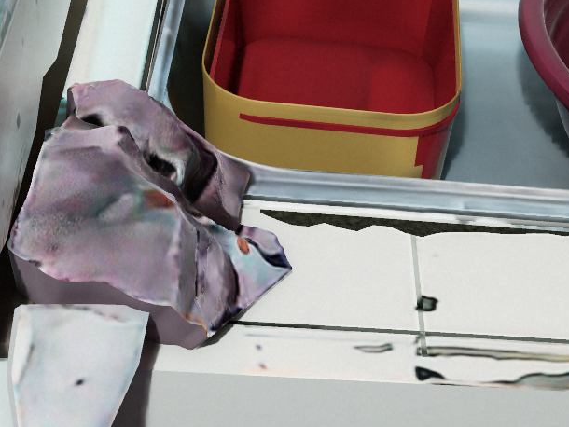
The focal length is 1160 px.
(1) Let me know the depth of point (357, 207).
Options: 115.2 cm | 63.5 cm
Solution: 63.5 cm
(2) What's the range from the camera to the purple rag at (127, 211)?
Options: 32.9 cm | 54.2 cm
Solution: 54.2 cm
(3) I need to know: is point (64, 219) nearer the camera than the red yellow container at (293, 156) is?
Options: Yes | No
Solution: Yes
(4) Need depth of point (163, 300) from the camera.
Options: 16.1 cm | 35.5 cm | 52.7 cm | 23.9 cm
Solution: 52.7 cm
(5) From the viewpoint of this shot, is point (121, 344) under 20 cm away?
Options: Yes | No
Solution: No
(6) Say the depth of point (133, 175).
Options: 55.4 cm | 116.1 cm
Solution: 55.4 cm
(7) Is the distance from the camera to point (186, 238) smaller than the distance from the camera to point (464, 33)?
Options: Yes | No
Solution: Yes
